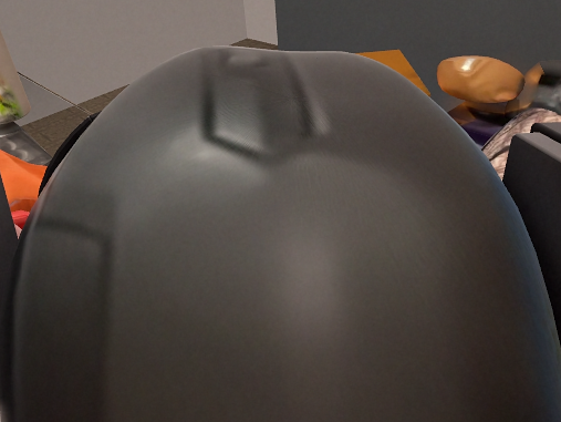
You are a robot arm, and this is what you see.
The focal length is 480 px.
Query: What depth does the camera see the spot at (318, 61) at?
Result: 3 in
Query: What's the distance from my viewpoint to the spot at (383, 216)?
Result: 2 in
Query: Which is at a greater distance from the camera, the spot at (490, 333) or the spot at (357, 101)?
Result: the spot at (357, 101)
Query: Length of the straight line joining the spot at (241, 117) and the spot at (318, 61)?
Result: 1 in
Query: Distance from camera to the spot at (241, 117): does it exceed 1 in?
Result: yes
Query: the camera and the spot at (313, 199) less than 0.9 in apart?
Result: no
